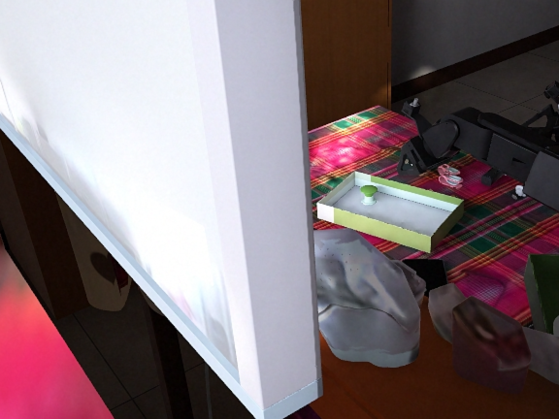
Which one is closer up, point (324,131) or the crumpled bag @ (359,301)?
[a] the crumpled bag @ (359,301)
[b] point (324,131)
a
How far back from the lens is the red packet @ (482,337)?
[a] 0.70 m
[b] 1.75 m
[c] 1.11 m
a
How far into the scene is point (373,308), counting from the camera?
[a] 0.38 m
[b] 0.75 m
b
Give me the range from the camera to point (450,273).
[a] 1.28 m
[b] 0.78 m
a
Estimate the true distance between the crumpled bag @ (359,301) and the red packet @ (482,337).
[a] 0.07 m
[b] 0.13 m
b
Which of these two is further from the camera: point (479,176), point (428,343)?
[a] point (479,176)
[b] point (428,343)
a
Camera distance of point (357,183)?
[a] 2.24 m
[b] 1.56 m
b
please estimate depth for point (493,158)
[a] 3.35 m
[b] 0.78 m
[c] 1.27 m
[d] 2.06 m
c
